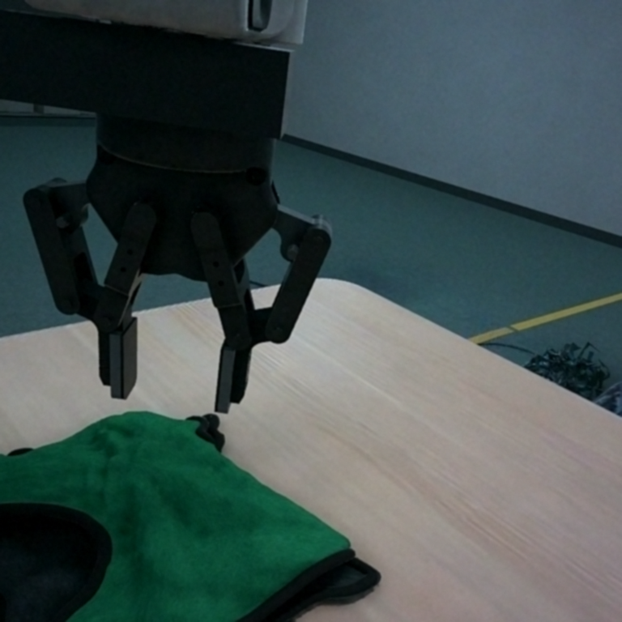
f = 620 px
- Compute the depth of the spot at column 383, row 437 in camera coordinates.
a: 48.2 centimeters
b: 85.8 centimeters
- a
- Compute the depth of the spot at column 0, row 461 in camera coordinates.
a: 36.6 centimeters
b: 66.8 centimeters
- a
- Compute the depth of the spot at column 340, row 524 in camera coordinates.
a: 38.9 centimeters
b: 85.2 centimeters
- a
- Compute the depth of the spot at column 104, row 76 in camera coordinates.
a: 10.7 centimeters
b: 18.6 centimeters
- b
- Compute the depth of the spot at column 91, row 526 in camera coordinates.
a: 31.8 centimeters
b: 90.1 centimeters
c: 53.6 centimeters
- a
